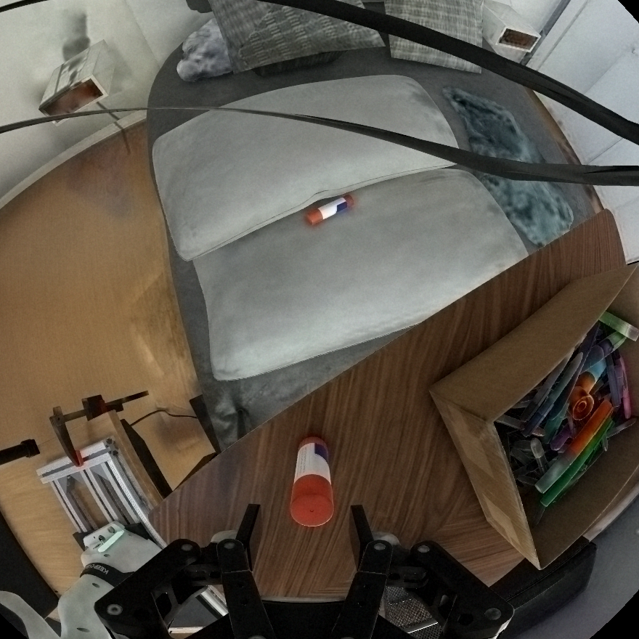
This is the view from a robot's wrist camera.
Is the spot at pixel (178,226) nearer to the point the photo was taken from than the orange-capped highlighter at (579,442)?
no
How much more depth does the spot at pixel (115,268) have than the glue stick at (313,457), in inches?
about 40.0 inches
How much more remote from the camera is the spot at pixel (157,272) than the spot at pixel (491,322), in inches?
about 37.9 inches
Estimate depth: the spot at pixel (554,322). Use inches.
about 8.4 inches
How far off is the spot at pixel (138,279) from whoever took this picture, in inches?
about 48.3 inches
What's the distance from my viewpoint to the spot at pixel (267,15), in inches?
about 21.5 inches
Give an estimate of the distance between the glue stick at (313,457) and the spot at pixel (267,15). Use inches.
about 41.7 inches
